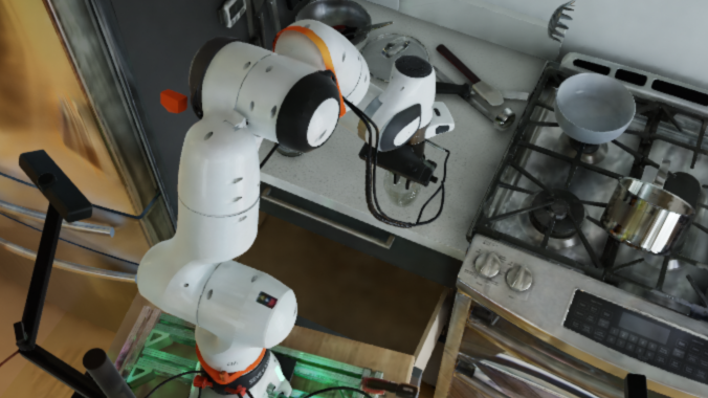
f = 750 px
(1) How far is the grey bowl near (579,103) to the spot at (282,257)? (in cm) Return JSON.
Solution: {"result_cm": 92}
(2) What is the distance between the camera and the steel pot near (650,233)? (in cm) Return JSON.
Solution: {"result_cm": 146}
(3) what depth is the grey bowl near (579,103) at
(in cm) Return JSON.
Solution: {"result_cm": 177}
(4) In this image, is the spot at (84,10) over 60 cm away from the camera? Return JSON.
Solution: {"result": true}
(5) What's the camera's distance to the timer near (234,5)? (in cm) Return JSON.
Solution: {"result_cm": 165}
